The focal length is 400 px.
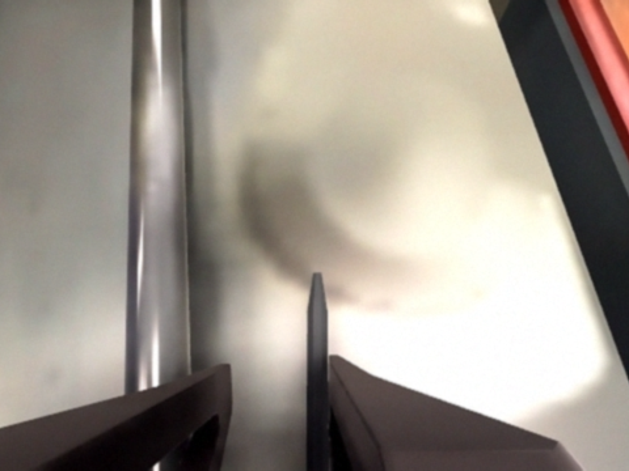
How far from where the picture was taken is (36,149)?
156 mm

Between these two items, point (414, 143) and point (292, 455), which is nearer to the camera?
point (292, 455)

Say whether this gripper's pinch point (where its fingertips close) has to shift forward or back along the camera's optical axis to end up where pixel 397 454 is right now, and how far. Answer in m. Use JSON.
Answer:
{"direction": "back", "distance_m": 0.076}

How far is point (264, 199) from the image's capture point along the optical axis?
147 mm

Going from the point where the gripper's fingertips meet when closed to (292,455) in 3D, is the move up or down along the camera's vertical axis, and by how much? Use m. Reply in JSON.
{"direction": "down", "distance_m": 0.025}

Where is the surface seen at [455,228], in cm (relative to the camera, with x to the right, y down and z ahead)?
(5.0, -0.3, 14.2)

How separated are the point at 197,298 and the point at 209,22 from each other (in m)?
0.121

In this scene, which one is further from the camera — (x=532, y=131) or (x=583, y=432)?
(x=532, y=131)

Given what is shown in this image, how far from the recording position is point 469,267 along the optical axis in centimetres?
13.8

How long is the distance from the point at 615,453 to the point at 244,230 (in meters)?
0.135

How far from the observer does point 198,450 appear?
0.309ft

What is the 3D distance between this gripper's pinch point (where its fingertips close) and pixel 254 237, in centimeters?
5.2

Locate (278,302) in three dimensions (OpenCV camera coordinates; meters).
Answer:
(-0.012, 0.023, 0.135)

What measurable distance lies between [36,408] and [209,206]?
8.3 cm

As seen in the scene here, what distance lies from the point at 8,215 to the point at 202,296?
3.11 inches

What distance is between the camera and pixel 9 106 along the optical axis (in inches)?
6.42

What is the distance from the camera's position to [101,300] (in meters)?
0.136

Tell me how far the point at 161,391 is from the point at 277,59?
0.458 ft

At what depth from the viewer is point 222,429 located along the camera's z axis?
0.102 meters

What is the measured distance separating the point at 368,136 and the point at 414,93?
0.028m

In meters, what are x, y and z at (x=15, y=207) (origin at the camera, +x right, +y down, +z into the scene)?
(-0.109, -0.010, 0.148)

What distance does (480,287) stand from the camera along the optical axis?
0.444ft

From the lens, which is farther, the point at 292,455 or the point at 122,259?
the point at 122,259

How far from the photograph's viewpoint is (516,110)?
15.8 centimetres

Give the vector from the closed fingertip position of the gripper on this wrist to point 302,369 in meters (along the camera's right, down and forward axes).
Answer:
(0.006, 0.002, 0.015)
